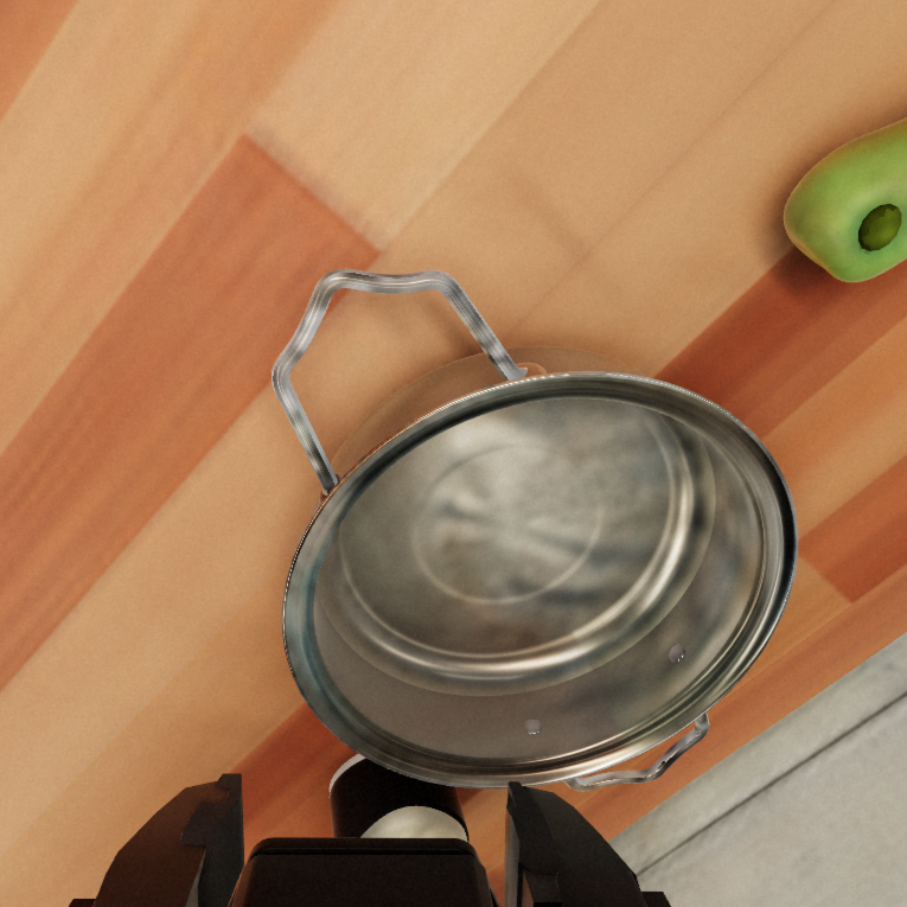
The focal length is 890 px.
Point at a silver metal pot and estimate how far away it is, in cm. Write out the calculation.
Location: (601, 547)
Opposite edges: (393, 770), (593, 353)
Size in the image = sqrt((593 - 393)^2 + (770 - 353)^2) = 462 px
True size: about 9.5 cm
Distance from the camera = focal length * true size / size in the image = 890 * 9.5 / 462 = 18.3 cm
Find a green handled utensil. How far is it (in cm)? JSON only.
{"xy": [861, 225], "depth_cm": 14.4}
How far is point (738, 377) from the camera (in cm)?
18.1
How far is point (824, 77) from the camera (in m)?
0.15
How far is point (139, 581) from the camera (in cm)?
19.2
